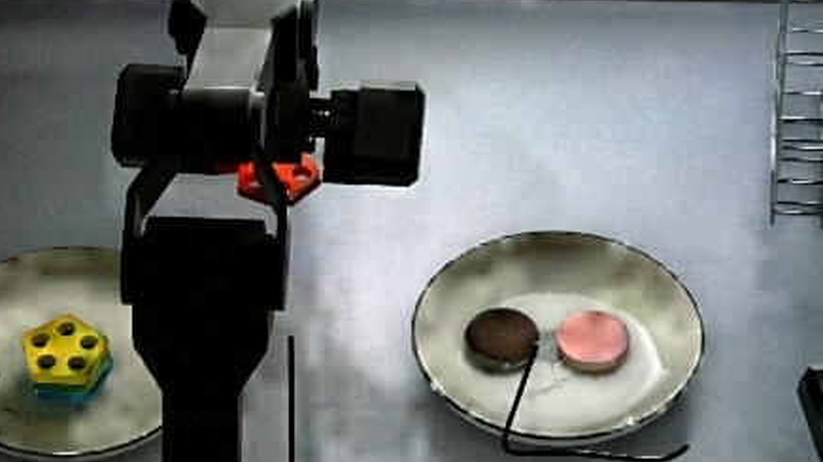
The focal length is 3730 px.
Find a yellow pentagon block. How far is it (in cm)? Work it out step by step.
Position in the image: (70, 349)
Edges: (22, 349), (109, 349)
Apparent size = 109 - 22 = 87 px
Real size ≈ 5.3 cm
Distance from the camera = focal length · real size / apparent size = 3730 · 5.3 / 87 = 227.2 cm
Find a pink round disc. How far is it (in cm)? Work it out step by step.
Position in the image: (582, 336)
Edges: (557, 340), (629, 340)
Apparent size = 629 - 557 = 72 px
Real size ≈ 4.5 cm
Distance from the camera = focal length · real size / apparent size = 3730 · 4.5 / 72 = 233.1 cm
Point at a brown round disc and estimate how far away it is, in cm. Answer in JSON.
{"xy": [504, 327], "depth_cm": 231.4}
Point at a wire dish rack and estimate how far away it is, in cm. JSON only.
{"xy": [778, 78], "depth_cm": 240.0}
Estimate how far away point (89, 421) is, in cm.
228.9
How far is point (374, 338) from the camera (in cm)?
233.4
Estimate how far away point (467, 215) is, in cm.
240.5
